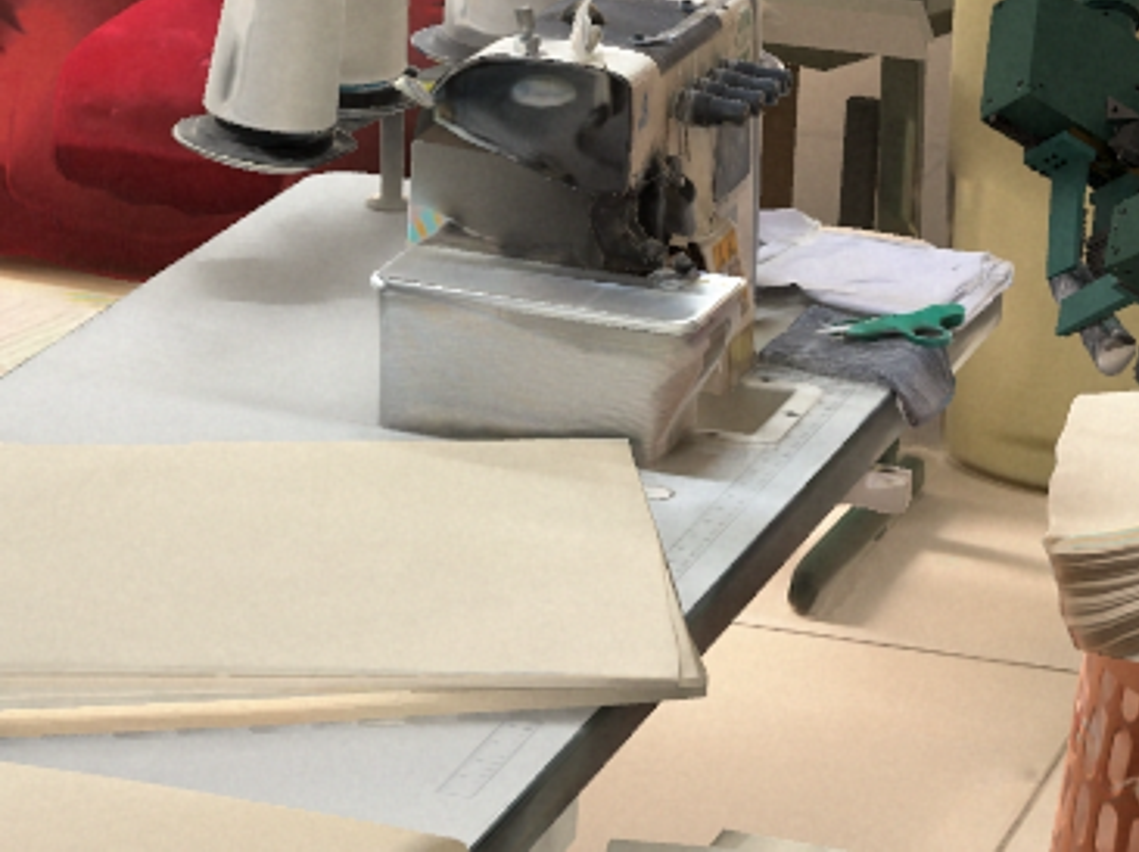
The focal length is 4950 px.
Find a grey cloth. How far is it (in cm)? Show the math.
Location: (916, 384)
Endpoints: (788, 326), (952, 397)
Apparent span = sqrt((952 - 788)^2 + (397 - 326)^2) = 179 px
True span: about 12.1 cm
Depth = focal length * true span / apparent span = 4950 * 12.1 / 179 = 334.6 cm
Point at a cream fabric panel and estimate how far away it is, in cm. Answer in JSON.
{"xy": [409, 595], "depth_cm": 276.8}
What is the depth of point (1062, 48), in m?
2.987
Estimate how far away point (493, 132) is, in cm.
311.2
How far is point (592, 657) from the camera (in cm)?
269.3
